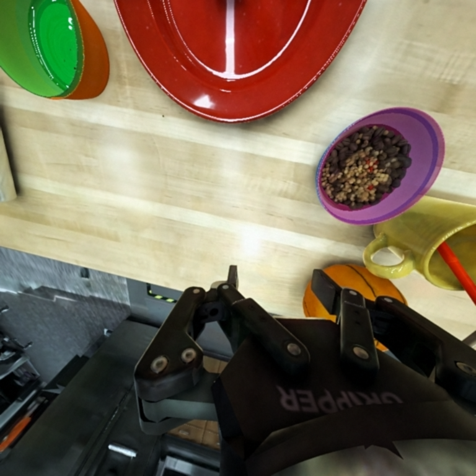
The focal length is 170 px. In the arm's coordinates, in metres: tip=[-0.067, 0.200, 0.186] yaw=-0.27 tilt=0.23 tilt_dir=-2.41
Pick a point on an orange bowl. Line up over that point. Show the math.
Orange bowl: pixel (90, 39)
Spot straight below the gripper: (269, 223)
Gap right in the image ≈ -0.223 m
Gap up in the image ≈ 0.211 m
Image right, in the arm's axes = (cos(yaw), sin(yaw)) = (cos(-0.27), sin(-0.27)) = (0.964, -0.267)
Image up, in the arm's axes = (-sin(yaw), cos(yaw)) = (0.267, 0.964)
Move = gap right · image right + gap up · image up = -0.223 · (0.964, -0.267) + 0.211 · (0.267, 0.964) = (-0.159, 0.263) m
New position = tip + move = (-0.067, 0.200) + (-0.159, 0.263) = (-0.226, 0.463) m
Length of the move = √((-0.159)² + 0.263²) = 0.307 m
Lined up already (within 0.02 m)? 0.307 ≥ 0.02, so no
